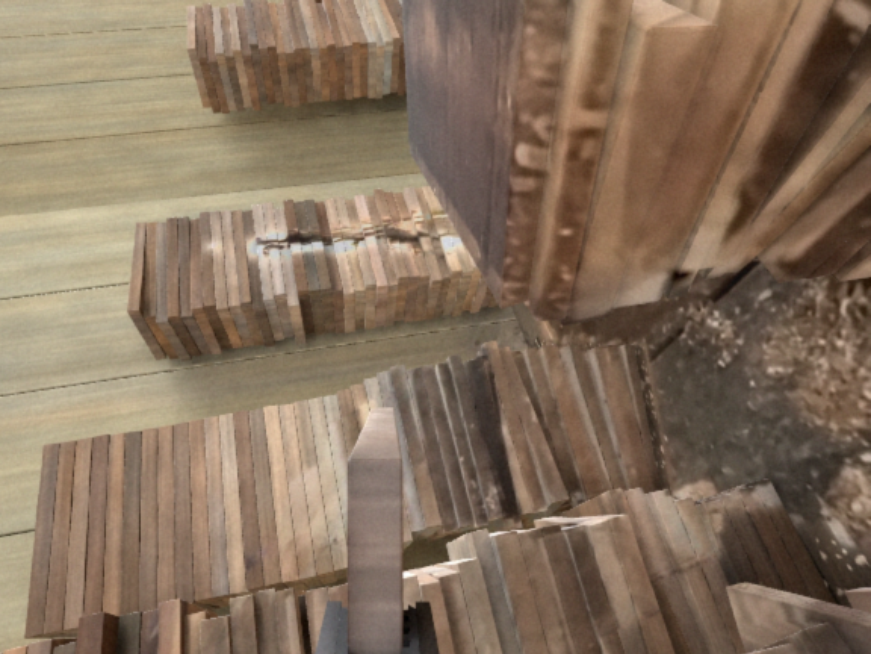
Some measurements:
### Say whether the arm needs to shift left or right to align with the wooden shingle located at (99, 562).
left

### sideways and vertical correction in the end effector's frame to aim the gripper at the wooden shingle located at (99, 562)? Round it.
0.22 m left, 0.14 m down

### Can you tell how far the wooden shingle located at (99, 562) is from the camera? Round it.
0.39 m

